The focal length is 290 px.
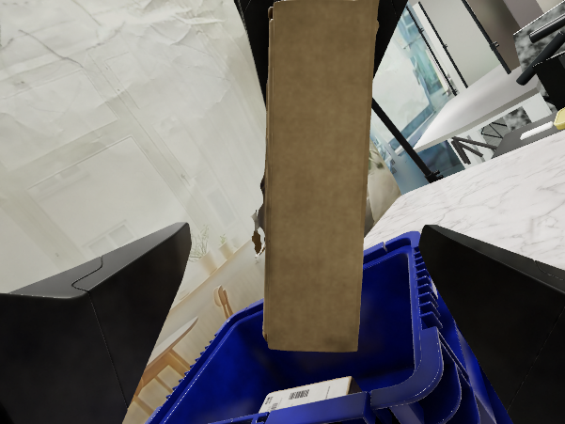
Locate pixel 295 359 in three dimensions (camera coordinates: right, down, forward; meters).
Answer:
(0.018, 0.201, 0.395)

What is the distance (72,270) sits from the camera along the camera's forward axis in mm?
66

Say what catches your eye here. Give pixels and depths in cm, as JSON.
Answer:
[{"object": "flat brown cardboard package", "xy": [301, 312], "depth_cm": 9.4}]

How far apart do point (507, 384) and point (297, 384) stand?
0.391m

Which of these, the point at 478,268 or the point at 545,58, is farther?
the point at 545,58

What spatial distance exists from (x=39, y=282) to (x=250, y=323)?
373 millimetres

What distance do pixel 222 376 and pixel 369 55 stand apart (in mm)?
383

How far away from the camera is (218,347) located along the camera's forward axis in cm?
37.8

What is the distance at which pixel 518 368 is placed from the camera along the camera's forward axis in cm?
7.1

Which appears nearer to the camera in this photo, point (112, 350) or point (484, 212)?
point (112, 350)

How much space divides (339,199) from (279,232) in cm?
2.1

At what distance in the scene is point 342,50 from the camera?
8.7 centimetres

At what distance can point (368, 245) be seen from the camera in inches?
30.24

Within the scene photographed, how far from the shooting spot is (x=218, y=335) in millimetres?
397

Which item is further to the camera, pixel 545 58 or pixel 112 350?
pixel 545 58

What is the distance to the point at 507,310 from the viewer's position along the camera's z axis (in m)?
0.073

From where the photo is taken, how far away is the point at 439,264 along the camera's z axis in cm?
9.7

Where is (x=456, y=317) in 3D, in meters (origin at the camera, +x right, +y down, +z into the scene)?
(0.054, 0.033, 0.091)
